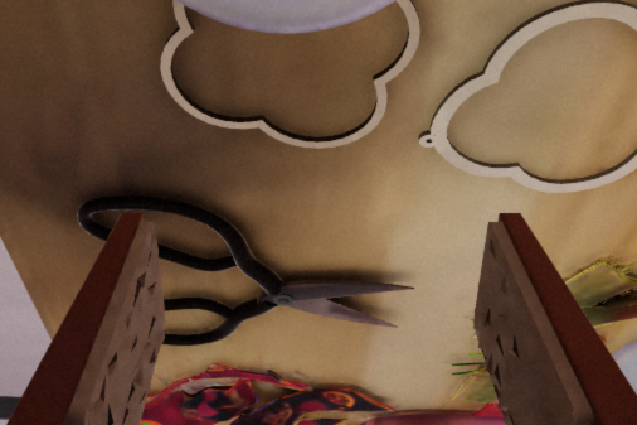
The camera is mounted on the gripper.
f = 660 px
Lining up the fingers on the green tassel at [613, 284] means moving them 13 centimetres to the right and 11 centimetres down.
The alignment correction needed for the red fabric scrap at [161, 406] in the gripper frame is 9 centimetres to the left and 25 centimetres down.
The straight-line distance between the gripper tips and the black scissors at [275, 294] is 19 centimetres.
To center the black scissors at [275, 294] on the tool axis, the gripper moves 1 centimetre to the left and 12 centimetres down.
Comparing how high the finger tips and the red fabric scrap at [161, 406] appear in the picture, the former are higher.
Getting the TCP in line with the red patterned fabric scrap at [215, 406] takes 5 centimetres to the left and 24 centimetres down.
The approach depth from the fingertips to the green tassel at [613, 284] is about 14 centimetres.
